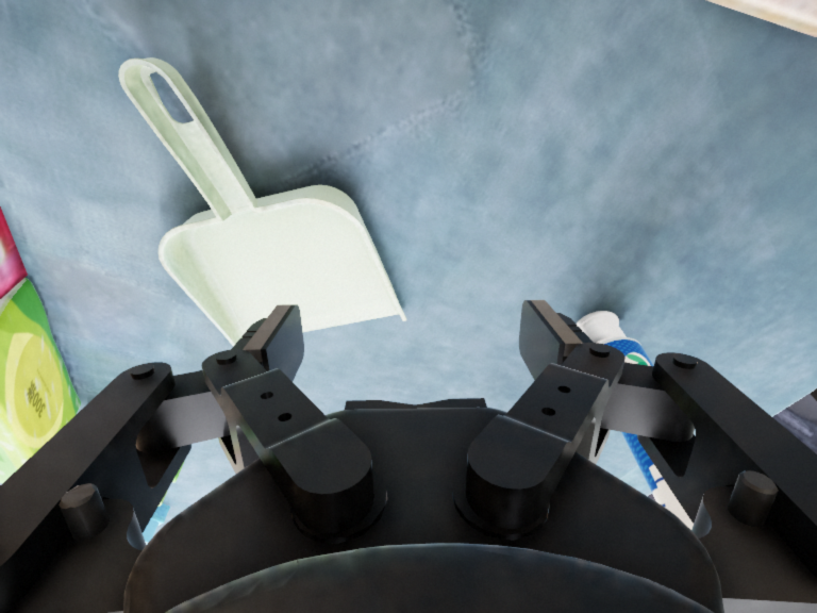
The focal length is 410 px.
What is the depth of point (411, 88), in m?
0.193
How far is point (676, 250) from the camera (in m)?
0.258
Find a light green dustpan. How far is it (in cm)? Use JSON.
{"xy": [322, 266], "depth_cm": 25.8}
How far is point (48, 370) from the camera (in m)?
0.286
